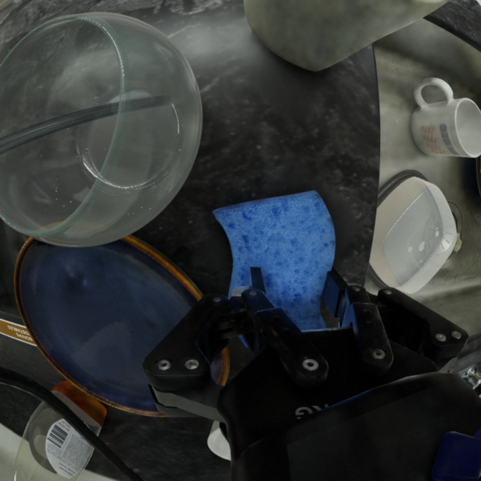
Question: Report fingertip-to-white mug @ column 455, row 121 range. (Unit: m)
Answer: Right now, the white mug @ column 455, row 121 is 0.282m from the gripper tips.

